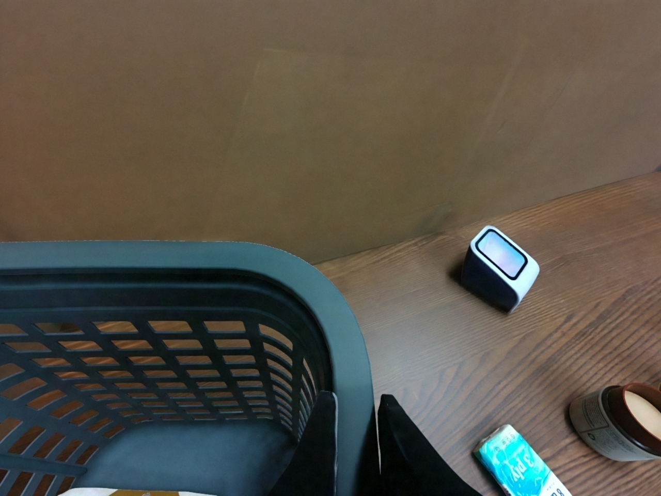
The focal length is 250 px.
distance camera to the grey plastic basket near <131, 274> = 145 millimeters
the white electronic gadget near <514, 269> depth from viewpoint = 424 millimeters
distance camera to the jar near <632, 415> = 262 millimeters
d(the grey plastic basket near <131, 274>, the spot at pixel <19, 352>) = 124 millimeters
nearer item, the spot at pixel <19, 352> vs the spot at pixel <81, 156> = the spot at pixel <19, 352>
